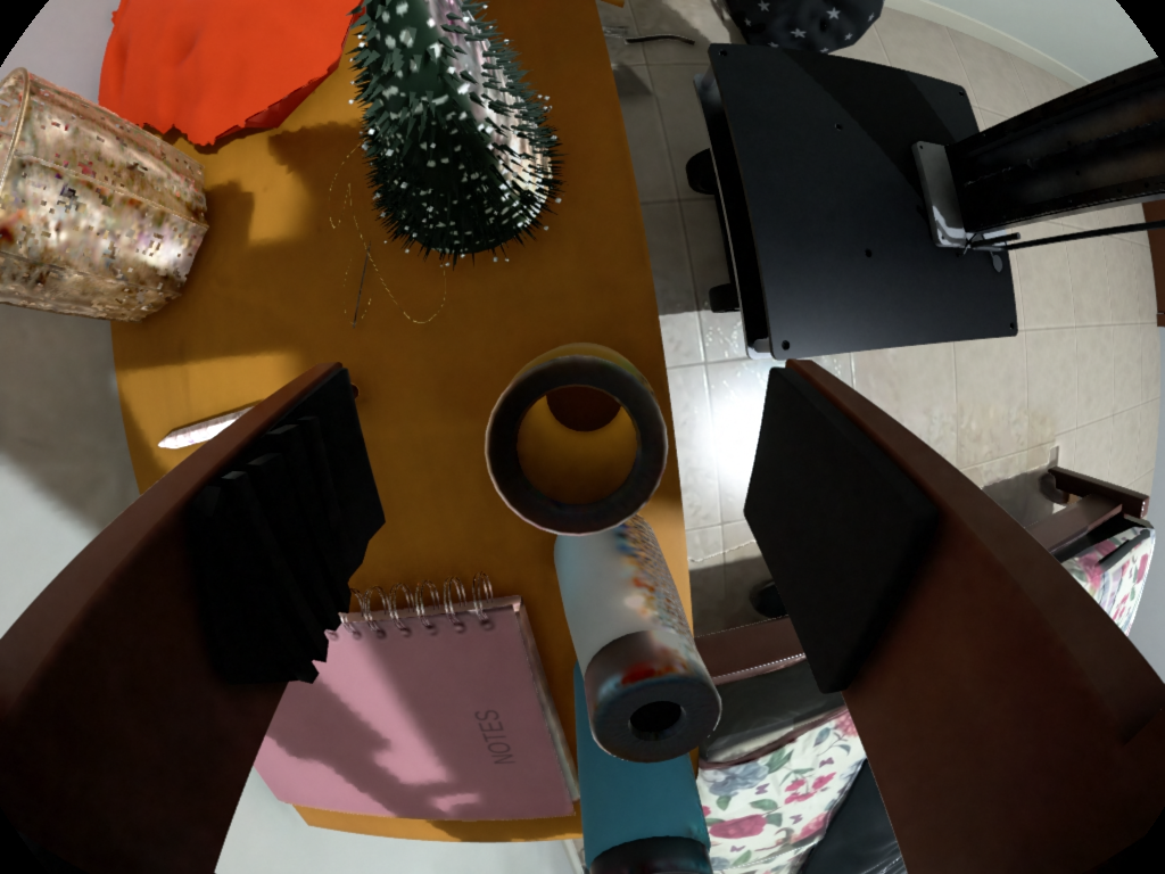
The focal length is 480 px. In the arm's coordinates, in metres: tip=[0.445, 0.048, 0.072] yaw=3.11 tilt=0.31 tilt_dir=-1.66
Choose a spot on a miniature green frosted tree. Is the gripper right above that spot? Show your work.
Miniature green frosted tree: pixel (470, 171)
Going straight down, the gripper lands at: (567, 387)
Gap right in the picture ≈ -0.021 m
Gap up in the picture ≈ 0.055 m
Picture right, in the arm's axes = (cos(yaw), sin(yaw)) = (cos(3.11), sin(3.11)) = (-1.000, 0.032)
Picture up, in the arm's axes = (-sin(yaw), cos(yaw)) = (-0.032, -1.000)
Move = gap right × picture right + gap up × picture up = -0.021 × (-1.000, 0.032) + 0.055 × (-0.032, -1.000) = (0.019, -0.056) m
New position = tip + move = (0.445, 0.048) + (0.019, -0.056) = (0.464, -0.008) m
Length of the move = √(0.019² + (-0.056)²) = 0.059 m
Lined up (within 0.02 m)? 0.059 ≥ 0.02, so no
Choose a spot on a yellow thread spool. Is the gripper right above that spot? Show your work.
Yellow thread spool: pixel (589, 475)
Going straight down, the gripper lands at: (567, 387)
Gap right in the picture ≈ 0.007 m
Gap up in the picture ≈ -0.018 m
Picture right, in the arm's axes = (cos(yaw), sin(yaw)) = (cos(3.11), sin(3.11)) = (-1.000, 0.032)
Picture up, in the arm's axes = (-sin(yaw), cos(yaw)) = (-0.032, -1.000)
Move = gap right × picture right + gap up × picture up = 0.007 × (-1.000, 0.032) + (-0.018) × (-0.032, -1.000) = (-0.006, 0.018) m
New position = tip + move = (0.445, 0.048) + (-0.006, 0.018) = (0.439, 0.066) m
Length of the move = √((-0.006)² + 0.018²) = 0.019 m
Lined up (within 0.02 m)? 0.019 < 0.02, so yes
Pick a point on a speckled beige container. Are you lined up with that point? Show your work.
Speckled beige container: pixel (162, 203)
Going straight down, the gripper lands at: (567, 387)
Gap right in the picture ≈ -0.175 m
Gap up in the picture ≈ 0.091 m
Picture right, in the arm's axes = (cos(yaw), sin(yaw)) = (cos(3.11), sin(3.11)) = (-1.000, 0.032)
Picture up, in the arm's axes = (-sin(yaw), cos(yaw)) = (-0.032, -1.000)
Move = gap right × picture right + gap up × picture up = -0.175 × (-1.000, 0.032) + 0.091 × (-0.032, -1.000) = (0.172, -0.097) m
New position = tip + move = (0.445, 0.048) + (0.172, -0.097) = (0.617, -0.049) m
Length of the move = √(0.172² + (-0.097)²) = 0.197 m
Lined up (within 0.02 m)? 0.197 ≥ 0.02, so no
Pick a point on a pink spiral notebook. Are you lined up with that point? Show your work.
Pink spiral notebook: pixel (388, 710)
Going straight down, the gripper lands at: (567, 387)
Gap right in the picture ≈ -0.089 m
Gap up in the picture ≈ -0.152 m
Picture right, in the arm's axes = (cos(yaw), sin(yaw)) = (cos(3.11), sin(3.11)) = (-1.000, 0.032)
Picture up, in the arm's axes = (-sin(yaw), cos(yaw)) = (-0.032, -1.000)
Move = gap right × picture right + gap up × picture up = -0.089 × (-1.000, 0.032) + (-0.152) × (-0.032, -1.000) = (0.094, 0.149) m
New position = tip + move = (0.445, 0.048) + (0.094, 0.149) = (0.539, 0.197) m
Length of the move = √(0.094² + 0.149²) = 0.176 m
Lined up (within 0.02 m)? 0.176 ≥ 0.02, so no
